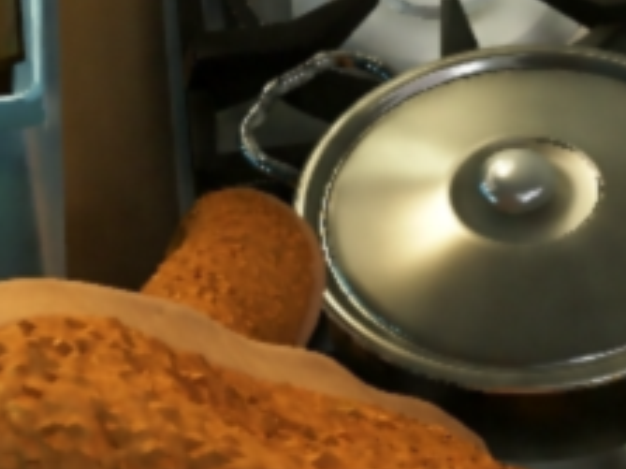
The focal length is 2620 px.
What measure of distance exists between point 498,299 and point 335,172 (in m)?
0.055

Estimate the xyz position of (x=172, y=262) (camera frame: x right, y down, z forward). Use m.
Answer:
(-0.026, 0.005, 0.485)

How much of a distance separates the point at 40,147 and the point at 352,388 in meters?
0.111

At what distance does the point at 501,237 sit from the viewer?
0.546 m

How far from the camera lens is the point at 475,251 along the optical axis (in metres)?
0.544

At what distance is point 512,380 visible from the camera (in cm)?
52.4

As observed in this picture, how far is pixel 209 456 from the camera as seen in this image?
1.199 feet

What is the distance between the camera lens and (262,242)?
1.686 feet

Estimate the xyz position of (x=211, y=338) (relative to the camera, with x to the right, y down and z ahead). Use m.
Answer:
(-0.016, 0.016, 0.412)

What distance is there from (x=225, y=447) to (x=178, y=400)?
11 millimetres

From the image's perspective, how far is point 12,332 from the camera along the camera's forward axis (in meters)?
0.375

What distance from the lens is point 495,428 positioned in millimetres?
542

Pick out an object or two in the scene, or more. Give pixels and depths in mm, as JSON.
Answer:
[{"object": "pot lid", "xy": [576, 189], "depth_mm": 554}, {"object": "silver pot", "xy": [475, 408], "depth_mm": 538}]

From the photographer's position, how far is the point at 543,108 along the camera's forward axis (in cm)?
57.3
